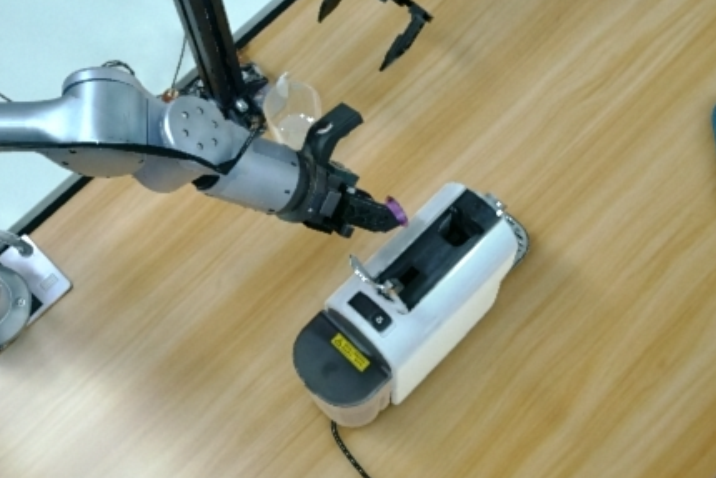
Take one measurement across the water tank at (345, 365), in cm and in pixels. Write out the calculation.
Physical size ≈ 7.6 cm
Edge pixels: (313, 398), (364, 347)
Size in the image = √((364 - 313)² + (398 - 347)²) = 72 px
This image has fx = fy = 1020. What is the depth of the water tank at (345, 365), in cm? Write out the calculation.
Distance = focal length × physical size / size in the image = 1020 × 7.6 / 72 = 107.7 cm
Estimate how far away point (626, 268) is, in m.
1.234
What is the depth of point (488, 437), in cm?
117.6
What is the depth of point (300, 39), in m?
1.390
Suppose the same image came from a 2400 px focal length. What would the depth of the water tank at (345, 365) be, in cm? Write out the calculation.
Distance = focal length × physical size / size in the image = 2400 × 7.6 / 72 = 253.3 cm
